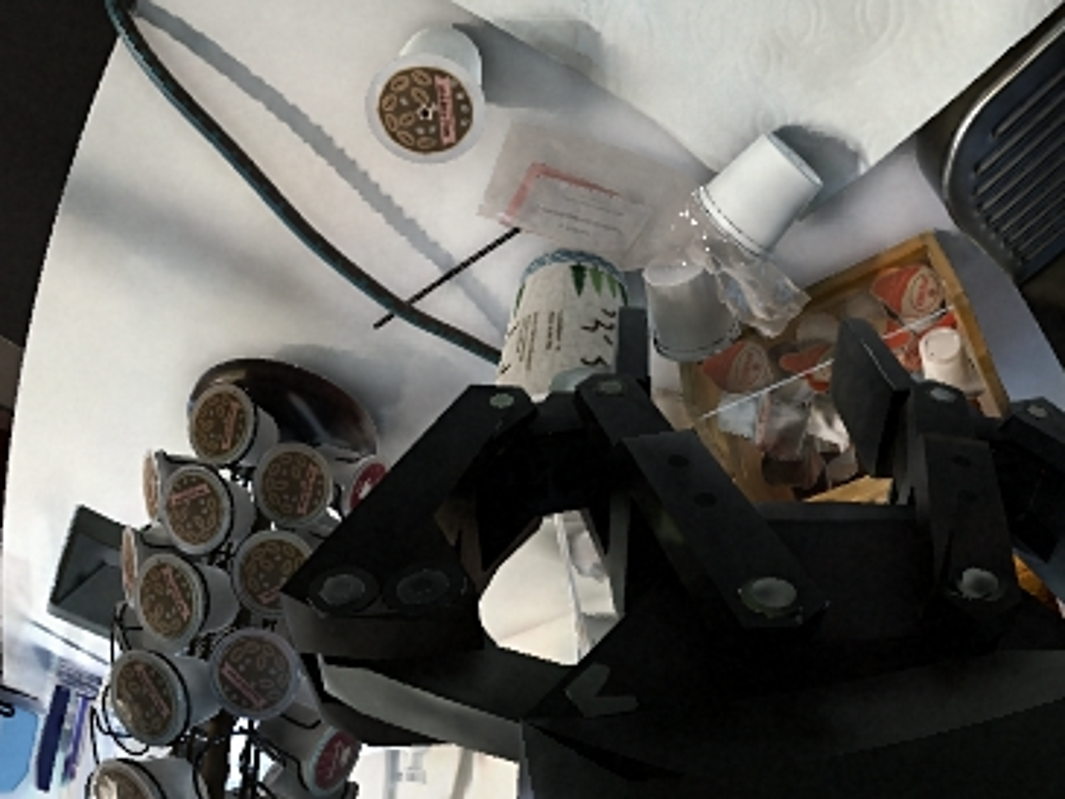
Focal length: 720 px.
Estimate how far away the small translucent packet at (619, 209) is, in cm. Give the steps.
True size ≈ 16.2 cm
Endpoints: (496, 157), (793, 283)
Apparent size = √((793 − 496)² + (283 − 157)²) = 323 px
Distance from the camera = focal length × true size ÷ apparent size = 720 × 16.2 ÷ 323 = 36.1 cm
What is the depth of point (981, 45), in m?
0.268
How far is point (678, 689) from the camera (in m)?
0.070
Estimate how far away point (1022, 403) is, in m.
0.122
